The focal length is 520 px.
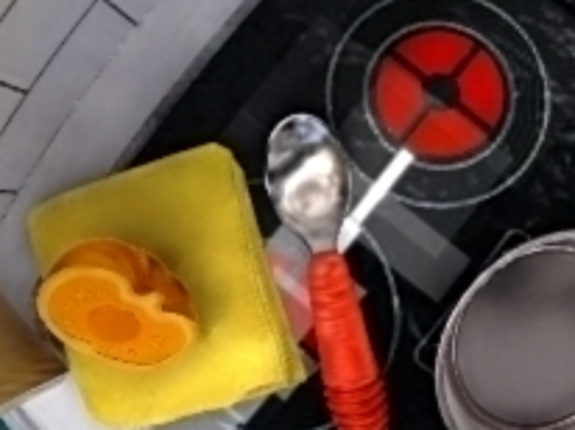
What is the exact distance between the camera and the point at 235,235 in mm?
200

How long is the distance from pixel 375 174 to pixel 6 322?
182 mm

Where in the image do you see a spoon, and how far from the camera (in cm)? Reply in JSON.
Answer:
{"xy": [297, 191], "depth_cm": 20.1}

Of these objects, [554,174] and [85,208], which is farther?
[85,208]

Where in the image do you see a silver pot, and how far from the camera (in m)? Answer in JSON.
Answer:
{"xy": [565, 381], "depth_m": 0.182}

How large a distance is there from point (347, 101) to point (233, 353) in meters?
0.109

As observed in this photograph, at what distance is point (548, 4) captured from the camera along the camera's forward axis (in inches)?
7.24

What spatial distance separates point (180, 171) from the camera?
0.678 feet

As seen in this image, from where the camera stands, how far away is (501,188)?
18.8 centimetres

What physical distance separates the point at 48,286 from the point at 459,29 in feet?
0.596

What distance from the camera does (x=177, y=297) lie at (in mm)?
182

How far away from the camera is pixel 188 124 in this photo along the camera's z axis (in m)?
0.211

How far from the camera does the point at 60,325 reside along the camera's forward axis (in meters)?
0.174

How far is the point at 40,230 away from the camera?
0.219 metres

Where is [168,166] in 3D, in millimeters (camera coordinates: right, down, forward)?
(-49, -19, 208)

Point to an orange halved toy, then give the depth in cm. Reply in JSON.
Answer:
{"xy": [121, 297], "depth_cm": 16.9}

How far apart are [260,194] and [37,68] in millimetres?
104

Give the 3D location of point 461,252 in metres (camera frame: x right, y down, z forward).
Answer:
(0.067, 0.015, 0.191)
